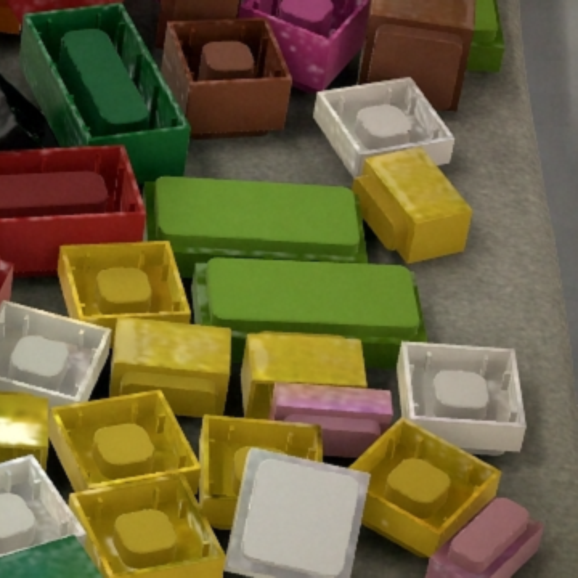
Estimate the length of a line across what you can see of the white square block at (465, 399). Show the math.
Real span ≈ 3.4 cm
Endpoints: (400, 395), (523, 403)
Span in pixels = sqrt((523 - 400)^2 + (403 - 395)^2) = 123 px
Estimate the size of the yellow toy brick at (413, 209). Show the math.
Real span ≈ 3.7 cm
Endpoints: (371, 157), (449, 253)
Span in pixels = sqrt((449 - 371)^2 + (253 - 157)^2) = 124 px
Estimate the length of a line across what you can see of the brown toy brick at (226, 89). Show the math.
Real span ≈ 3.7 cm
Endpoints: (223, 19), (229, 137)
Span in pixels = sqrt((229 - 223)^2 + (137 - 19)^2) = 118 px
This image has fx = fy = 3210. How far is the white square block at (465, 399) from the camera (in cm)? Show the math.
Depth = focal length * real span / span in pixels = 3210 * 3.4 / 123 = 88.7 cm
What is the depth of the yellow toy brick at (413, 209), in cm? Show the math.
Depth = focal length * real span / span in pixels = 3210 * 3.7 / 124 = 95.8 cm
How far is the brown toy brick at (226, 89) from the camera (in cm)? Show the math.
Depth = focal length * real span / span in pixels = 3210 * 3.7 / 118 = 100.7 cm
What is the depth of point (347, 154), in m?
0.965
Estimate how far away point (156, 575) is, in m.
0.819
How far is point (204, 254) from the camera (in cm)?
92.3
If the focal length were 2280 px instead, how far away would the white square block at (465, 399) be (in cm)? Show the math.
Depth = focal length * real span / span in pixels = 2280 * 3.4 / 123 = 63.0 cm
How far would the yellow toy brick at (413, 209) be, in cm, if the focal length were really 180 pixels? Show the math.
Depth = focal length * real span / span in pixels = 180 * 3.7 / 124 = 5.4 cm
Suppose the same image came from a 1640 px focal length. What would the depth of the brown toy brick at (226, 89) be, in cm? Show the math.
Depth = focal length * real span / span in pixels = 1640 * 3.7 / 118 = 51.4 cm
